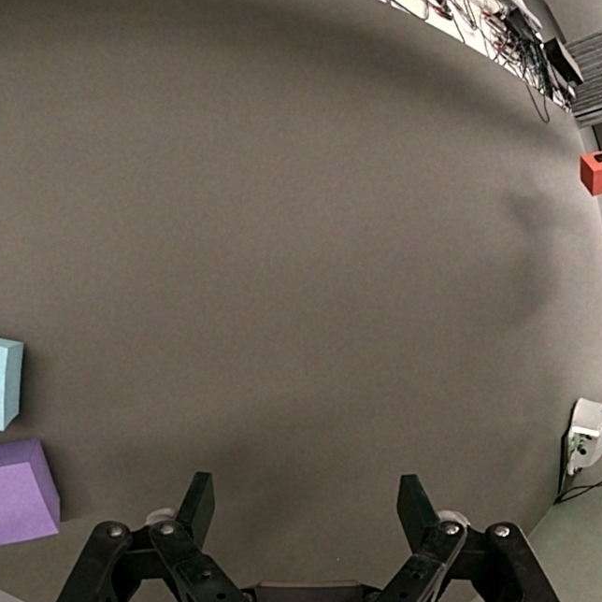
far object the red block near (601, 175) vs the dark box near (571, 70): The dark box
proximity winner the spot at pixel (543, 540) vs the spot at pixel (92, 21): The spot at pixel (92, 21)
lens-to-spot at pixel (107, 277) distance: 0.293 m
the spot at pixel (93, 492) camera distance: 0.268 m
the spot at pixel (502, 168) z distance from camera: 0.671 m
